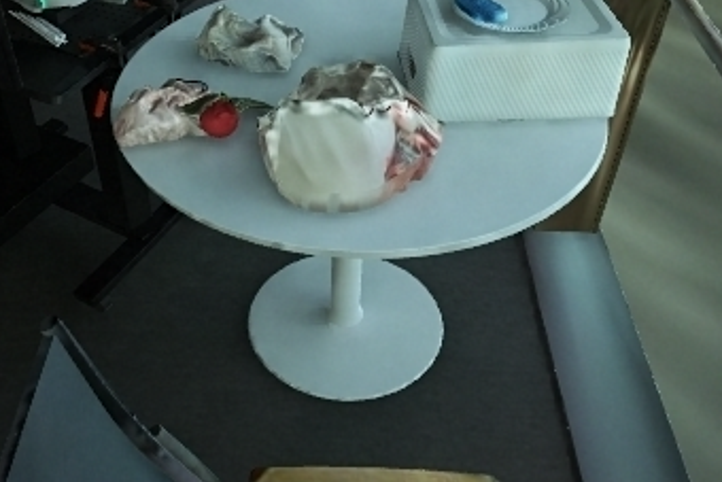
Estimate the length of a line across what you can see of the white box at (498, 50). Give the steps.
True span ≈ 44.7 cm
Opposite edges: (397, 54), (630, 45)
Span in the image = sqrt((630 - 397)^2 + (54 - 45)^2) = 233 px
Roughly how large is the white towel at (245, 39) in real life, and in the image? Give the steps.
True span ≈ 21.9 cm
Opposite edges: (202, 30), (299, 52)
Span in the image = sqrt((299 - 202)^2 + (52 - 30)^2) = 99 px
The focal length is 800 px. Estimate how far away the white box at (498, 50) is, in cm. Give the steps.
Distance from the camera = focal length * true span / span in the image = 800 * 44.7 / 233 = 153.5 cm
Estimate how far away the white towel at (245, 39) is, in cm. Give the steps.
Distance from the camera = focal length * true span / span in the image = 800 * 21.9 / 99 = 177.0 cm
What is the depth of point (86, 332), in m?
2.186
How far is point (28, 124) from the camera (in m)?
2.389
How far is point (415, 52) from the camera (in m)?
1.577
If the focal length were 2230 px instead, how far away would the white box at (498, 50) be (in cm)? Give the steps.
Distance from the camera = focal length * true span / span in the image = 2230 * 44.7 / 233 = 427.8 cm
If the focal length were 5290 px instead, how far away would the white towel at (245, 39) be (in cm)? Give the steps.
Distance from the camera = focal length * true span / span in the image = 5290 * 21.9 / 99 = 1170.2 cm
